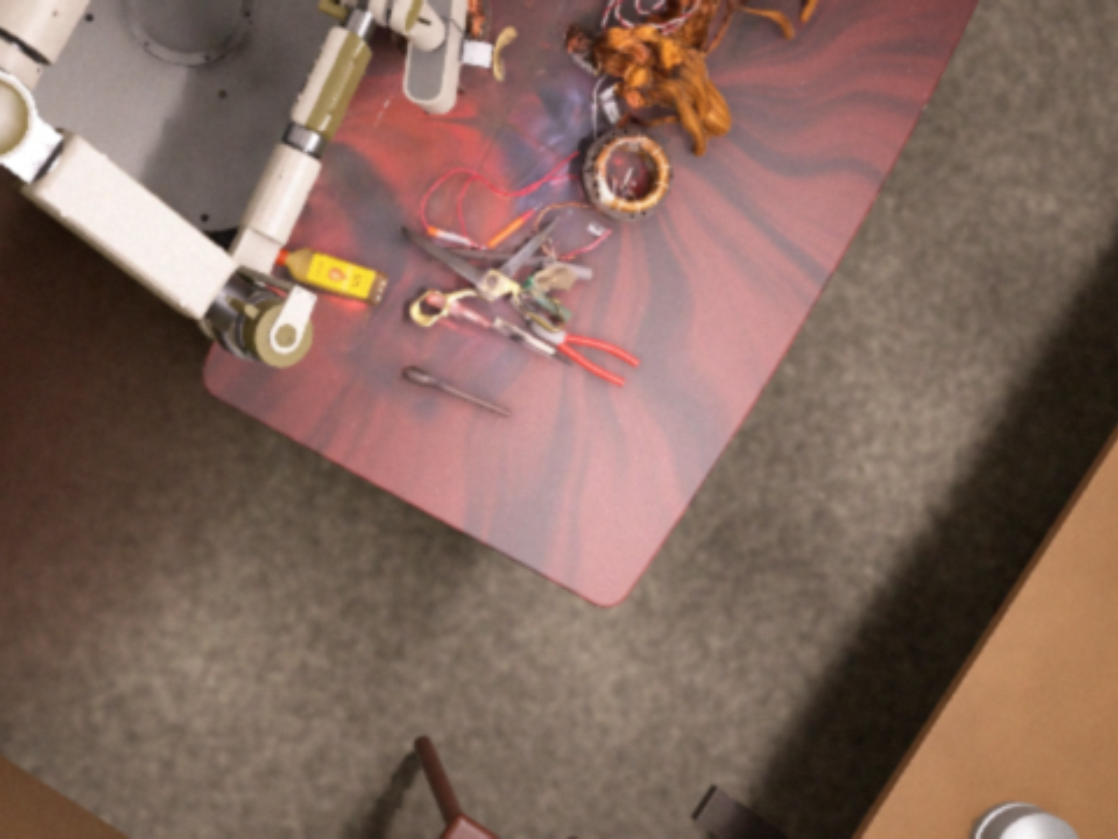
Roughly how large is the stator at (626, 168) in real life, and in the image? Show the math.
True size ≈ 11.8 cm
Opposite edges: (626, 128), (626, 221)
Size in the image = 221 - 128 = 93 px
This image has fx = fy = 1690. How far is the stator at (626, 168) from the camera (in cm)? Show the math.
Distance = focal length * true size / size in the image = 1690 * 11.8 / 93 = 214.4 cm
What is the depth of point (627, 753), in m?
2.959
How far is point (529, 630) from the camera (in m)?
2.932
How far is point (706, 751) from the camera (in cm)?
298.3
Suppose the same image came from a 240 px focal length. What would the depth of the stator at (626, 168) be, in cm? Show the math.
Distance = focal length * true size / size in the image = 240 * 11.8 / 93 = 30.5 cm
